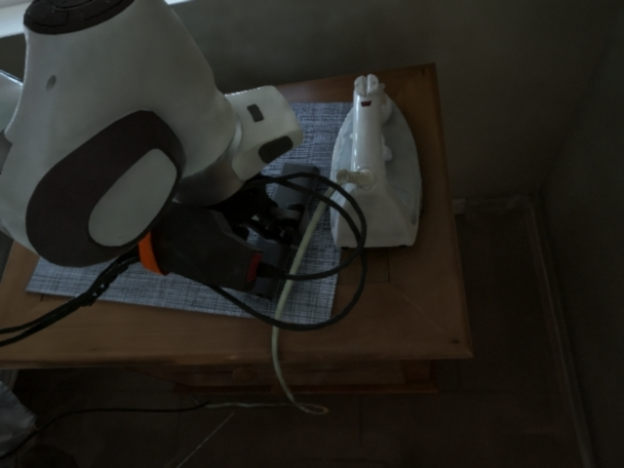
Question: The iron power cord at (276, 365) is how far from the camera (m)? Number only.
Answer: 0.526

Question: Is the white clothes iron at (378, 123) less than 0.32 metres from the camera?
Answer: no

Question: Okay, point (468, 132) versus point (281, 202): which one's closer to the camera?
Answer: point (281, 202)

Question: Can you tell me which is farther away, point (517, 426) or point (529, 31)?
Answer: point (517, 426)

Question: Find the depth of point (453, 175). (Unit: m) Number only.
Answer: 1.077

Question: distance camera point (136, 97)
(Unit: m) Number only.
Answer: 0.272

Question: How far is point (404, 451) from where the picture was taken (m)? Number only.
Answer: 1.003

